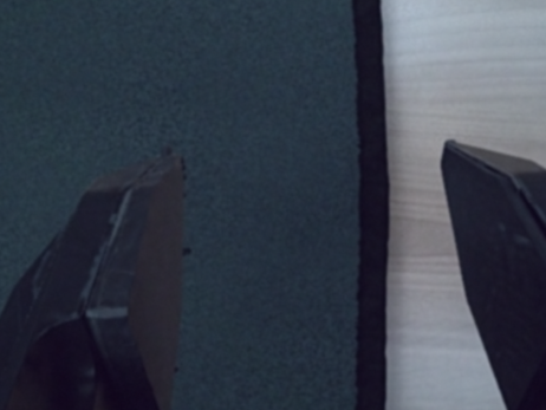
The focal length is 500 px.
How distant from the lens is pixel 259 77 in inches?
7.33

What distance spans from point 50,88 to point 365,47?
0.383ft

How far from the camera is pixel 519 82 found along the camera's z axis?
188mm

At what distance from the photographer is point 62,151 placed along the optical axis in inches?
7.37

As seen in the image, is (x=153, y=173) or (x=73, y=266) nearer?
(x=73, y=266)

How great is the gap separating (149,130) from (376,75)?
0.276ft

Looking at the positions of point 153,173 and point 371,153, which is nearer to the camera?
point 153,173

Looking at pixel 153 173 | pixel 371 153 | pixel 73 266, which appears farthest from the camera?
pixel 371 153

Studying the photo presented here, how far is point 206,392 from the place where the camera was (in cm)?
17.8

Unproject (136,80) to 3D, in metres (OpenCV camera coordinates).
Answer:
(-0.050, -0.046, 0.188)

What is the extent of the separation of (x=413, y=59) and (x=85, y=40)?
0.402 feet

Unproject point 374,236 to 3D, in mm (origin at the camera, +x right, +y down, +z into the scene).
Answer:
(34, 11, 171)

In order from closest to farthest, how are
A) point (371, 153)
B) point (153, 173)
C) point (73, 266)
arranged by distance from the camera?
1. point (73, 266)
2. point (153, 173)
3. point (371, 153)

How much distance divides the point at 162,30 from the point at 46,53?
0.145 feet

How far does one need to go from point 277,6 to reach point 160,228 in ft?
0.442

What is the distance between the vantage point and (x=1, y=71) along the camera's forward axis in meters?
0.191

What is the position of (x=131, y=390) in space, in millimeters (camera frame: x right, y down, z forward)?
(-19, 25, 67)

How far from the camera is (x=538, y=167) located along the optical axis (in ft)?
0.258

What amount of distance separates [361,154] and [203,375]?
9.6 centimetres

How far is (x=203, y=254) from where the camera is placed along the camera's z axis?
0.182m

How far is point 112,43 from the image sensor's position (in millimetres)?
190

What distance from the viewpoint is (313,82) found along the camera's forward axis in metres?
0.184

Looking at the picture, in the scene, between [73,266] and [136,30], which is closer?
[73,266]
